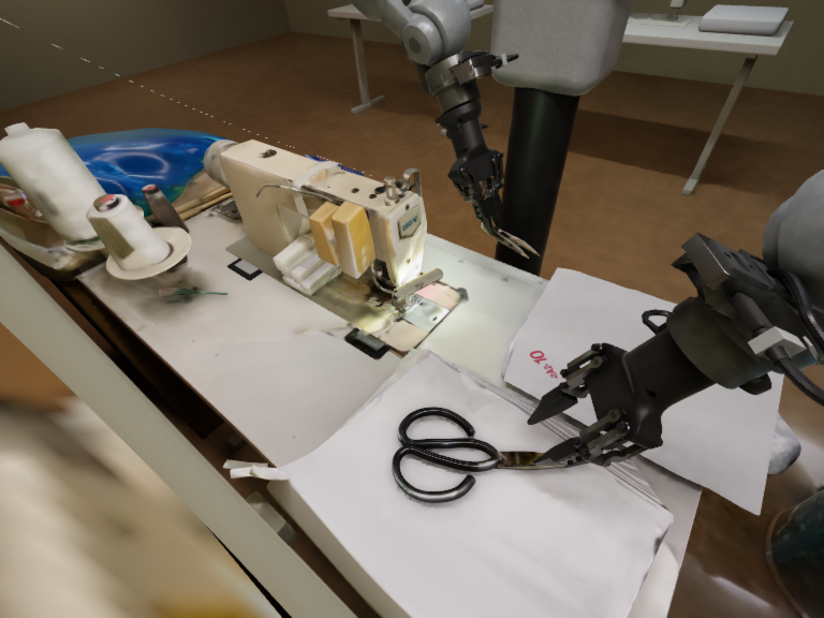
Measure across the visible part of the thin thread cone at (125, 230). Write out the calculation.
Actual size ≈ 7.0 cm
Opposite edges: (106, 248), (142, 217)
Size in the image = √((142 − 106)² + (248 − 217)²) = 48 px
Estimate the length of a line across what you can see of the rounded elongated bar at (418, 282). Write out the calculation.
Actual size ≈ 8.8 cm
Opposite edges: (391, 297), (442, 271)
Size in the image = √((442 − 391)² + (297 − 271)²) = 57 px
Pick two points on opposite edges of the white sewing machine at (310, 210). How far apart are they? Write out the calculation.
Actual size ≈ 51.8 cm
Opposite edges: (217, 152), (458, 303)
Size in the image = √((458 − 217)² + (303 − 152)²) = 284 px
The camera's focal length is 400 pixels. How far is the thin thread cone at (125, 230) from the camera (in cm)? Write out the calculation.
Distance from the camera = focal length × actual size ÷ size in the image = 400 × 7.0 ÷ 48 = 58.3 cm
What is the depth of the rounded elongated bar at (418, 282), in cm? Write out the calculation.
Distance from the camera = focal length × actual size ÷ size in the image = 400 × 8.8 ÷ 57 = 61.8 cm
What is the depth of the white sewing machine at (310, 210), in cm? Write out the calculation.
Distance from the camera = focal length × actual size ÷ size in the image = 400 × 51.8 ÷ 284 = 73.0 cm
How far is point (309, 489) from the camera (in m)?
0.40
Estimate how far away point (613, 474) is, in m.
0.44
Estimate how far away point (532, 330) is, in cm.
63.6
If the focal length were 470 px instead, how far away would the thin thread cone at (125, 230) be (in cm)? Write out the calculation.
Distance from the camera = focal length × actual size ÷ size in the image = 470 × 7.0 ÷ 48 = 68.5 cm
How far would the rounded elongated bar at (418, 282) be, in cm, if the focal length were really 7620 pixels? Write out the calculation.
Distance from the camera = focal length × actual size ÷ size in the image = 7620 × 8.8 ÷ 57 = 1176.4 cm
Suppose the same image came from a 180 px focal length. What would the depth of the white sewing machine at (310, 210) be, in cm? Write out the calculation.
Distance from the camera = focal length × actual size ÷ size in the image = 180 × 51.8 ÷ 284 = 32.8 cm
